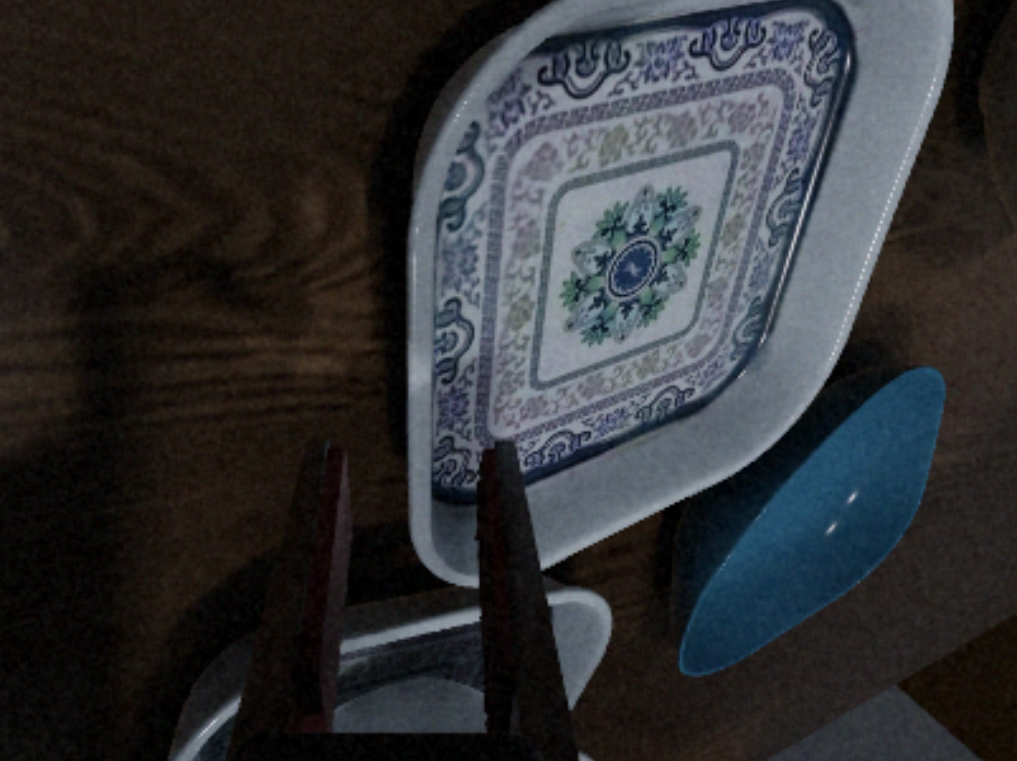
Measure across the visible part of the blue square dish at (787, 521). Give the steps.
Physical size ≈ 13.9 cm
Edge pixels: (669, 625), (945, 400)
Apparent size = √((945 - 669)² + (625 - 400)²) = 356 px
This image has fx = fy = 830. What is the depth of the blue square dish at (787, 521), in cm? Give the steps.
Distance = focal length × physical size / apparent size = 830 × 13.9 / 356 = 32.4 cm
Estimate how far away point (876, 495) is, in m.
0.362
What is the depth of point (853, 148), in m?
0.218
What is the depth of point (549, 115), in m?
0.169
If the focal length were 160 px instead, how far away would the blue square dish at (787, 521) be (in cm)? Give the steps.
Distance = focal length × physical size / apparent size = 160 × 13.9 / 356 = 6.2 cm
